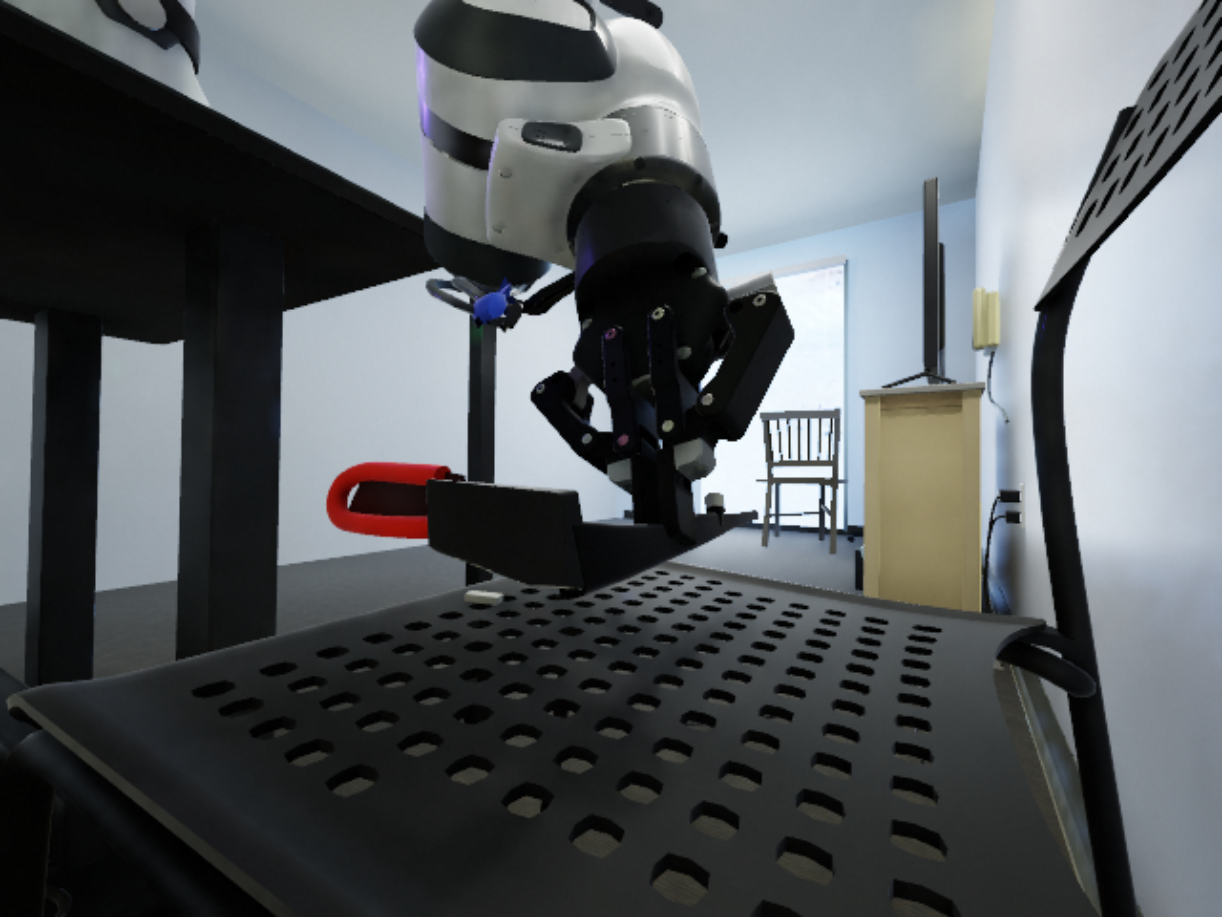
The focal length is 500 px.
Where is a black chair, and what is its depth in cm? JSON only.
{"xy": [212, 847], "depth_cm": 11.1}
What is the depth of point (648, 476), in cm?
20.9
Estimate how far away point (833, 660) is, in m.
0.243
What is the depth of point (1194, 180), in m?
0.393
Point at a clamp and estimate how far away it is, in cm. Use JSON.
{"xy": [531, 547], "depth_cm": 13.4}
